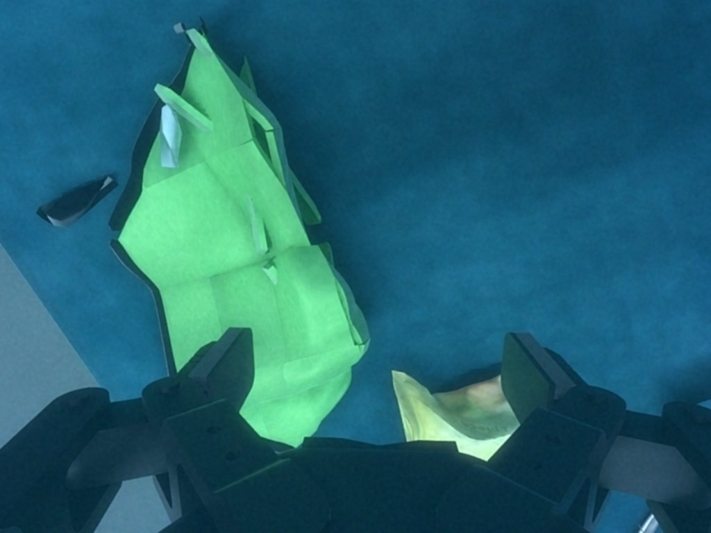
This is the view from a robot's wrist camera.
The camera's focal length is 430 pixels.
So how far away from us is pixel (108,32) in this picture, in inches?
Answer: Seen from the camera, pixel (108,32) lies at a depth of 8.6 in.
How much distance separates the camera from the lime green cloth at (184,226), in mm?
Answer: The distance from the camera to the lime green cloth at (184,226) is 220 mm.
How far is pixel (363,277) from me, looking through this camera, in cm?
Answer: The z-distance from the camera to pixel (363,277) is 24.7 cm.
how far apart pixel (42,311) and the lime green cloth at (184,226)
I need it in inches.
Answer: The lime green cloth at (184,226) lies at a distance from pixel (42,311) of about 42.6 in.
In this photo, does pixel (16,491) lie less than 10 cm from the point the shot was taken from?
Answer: Yes.
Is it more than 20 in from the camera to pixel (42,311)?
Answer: Yes.
